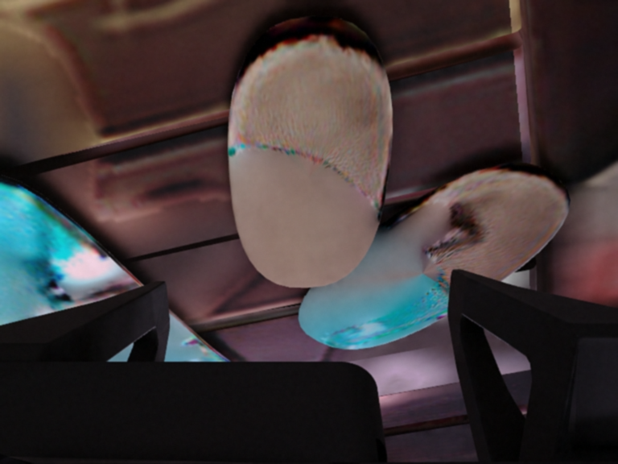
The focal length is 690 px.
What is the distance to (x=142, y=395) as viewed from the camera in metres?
0.101

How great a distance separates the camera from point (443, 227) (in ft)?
0.895

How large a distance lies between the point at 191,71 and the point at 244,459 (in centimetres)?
16.8

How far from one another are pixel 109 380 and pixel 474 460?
1.388 feet

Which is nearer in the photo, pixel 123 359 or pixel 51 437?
pixel 51 437

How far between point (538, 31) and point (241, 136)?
0.340 feet

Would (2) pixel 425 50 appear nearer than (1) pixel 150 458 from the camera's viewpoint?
No

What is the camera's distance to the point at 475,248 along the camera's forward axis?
28.1cm

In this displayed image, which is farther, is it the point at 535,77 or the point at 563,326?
the point at 535,77

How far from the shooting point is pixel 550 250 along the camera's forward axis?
0.960 ft

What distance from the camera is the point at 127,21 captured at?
21.9 cm

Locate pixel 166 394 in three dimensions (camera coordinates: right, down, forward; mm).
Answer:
(-21, 24, 101)

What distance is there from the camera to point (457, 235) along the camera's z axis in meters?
0.276

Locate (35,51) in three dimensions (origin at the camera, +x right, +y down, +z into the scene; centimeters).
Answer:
(-8.9, -5.8, 22.6)

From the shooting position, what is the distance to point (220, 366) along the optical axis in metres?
0.104

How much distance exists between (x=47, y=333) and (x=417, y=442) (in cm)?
37.7

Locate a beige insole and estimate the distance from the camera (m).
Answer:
(334, 136), 0.242 m

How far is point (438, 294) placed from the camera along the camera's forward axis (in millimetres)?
302
